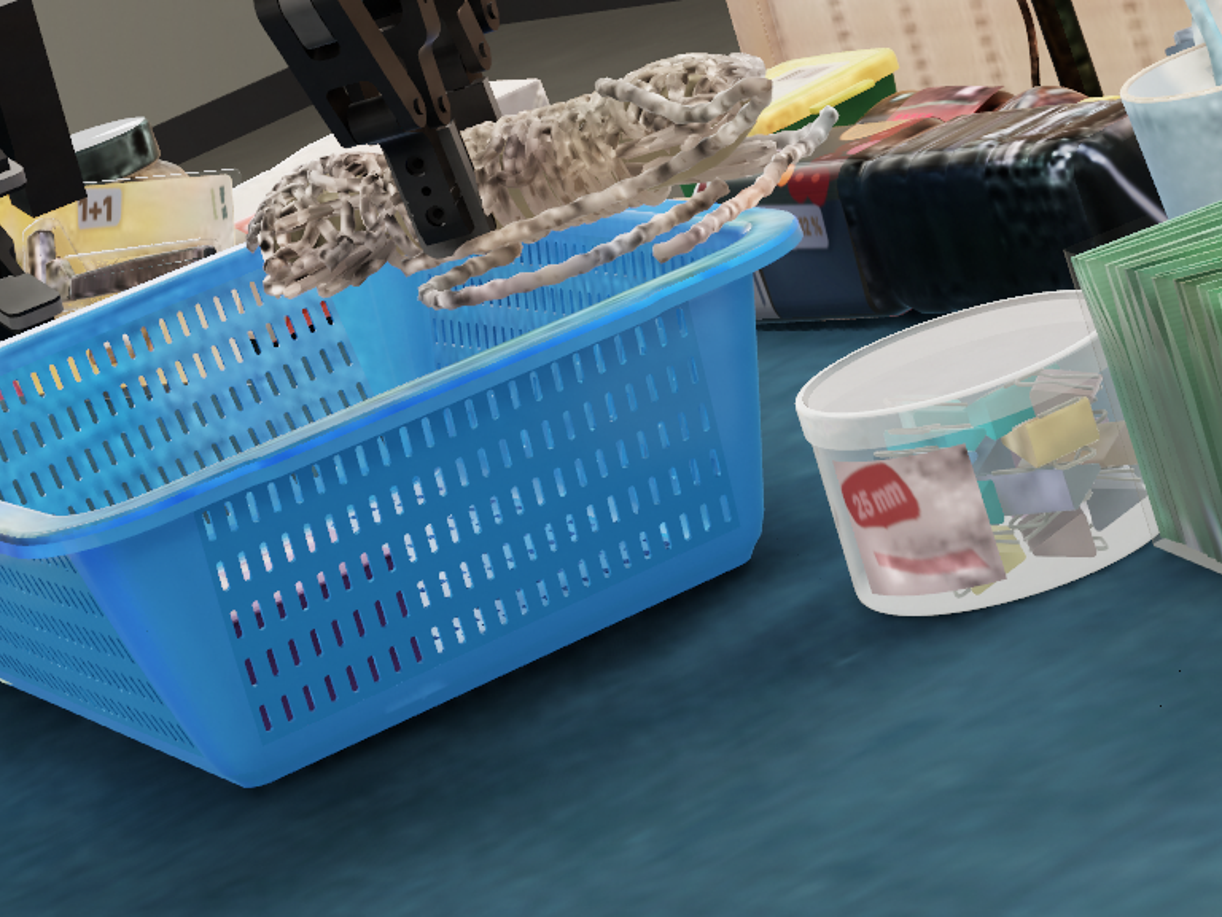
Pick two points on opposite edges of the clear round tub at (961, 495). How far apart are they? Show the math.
True span ≈ 5.2 cm
Edge pixels: (966, 430), (1009, 601)
Span in pixels = √((1009 − 966)² + (601 − 430)²) = 176 px
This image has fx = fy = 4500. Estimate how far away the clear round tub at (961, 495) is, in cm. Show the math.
Depth = focal length × true span / span in pixels = 4500 × 5.2 / 176 = 133.0 cm
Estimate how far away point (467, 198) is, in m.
1.293
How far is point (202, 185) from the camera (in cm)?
196.7
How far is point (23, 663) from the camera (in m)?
1.498
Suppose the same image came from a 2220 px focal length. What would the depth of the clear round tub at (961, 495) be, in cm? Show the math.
Depth = focal length × true span / span in pixels = 2220 × 5.2 / 176 = 65.6 cm
